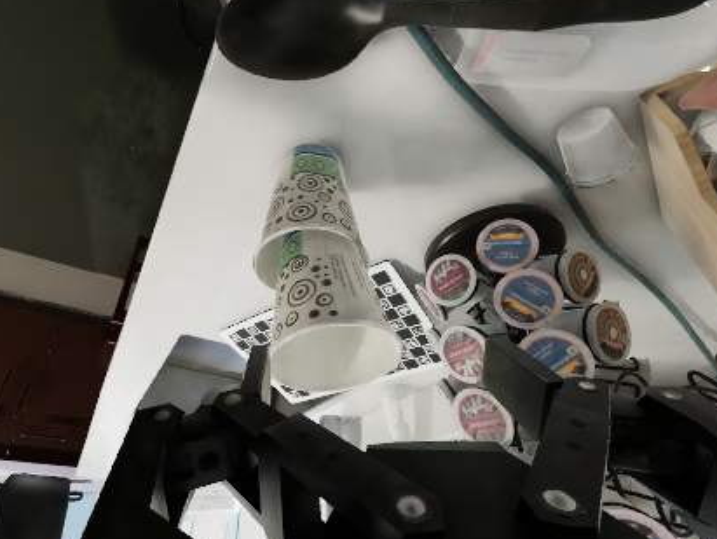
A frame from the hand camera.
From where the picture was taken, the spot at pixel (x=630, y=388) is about 354 mm away.
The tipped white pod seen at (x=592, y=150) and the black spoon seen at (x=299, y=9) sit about 239 mm from each other.
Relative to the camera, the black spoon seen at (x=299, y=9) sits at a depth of 256 mm.
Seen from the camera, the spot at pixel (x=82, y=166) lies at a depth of 1274 mm.
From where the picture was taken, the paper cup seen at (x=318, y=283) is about 243 mm away.
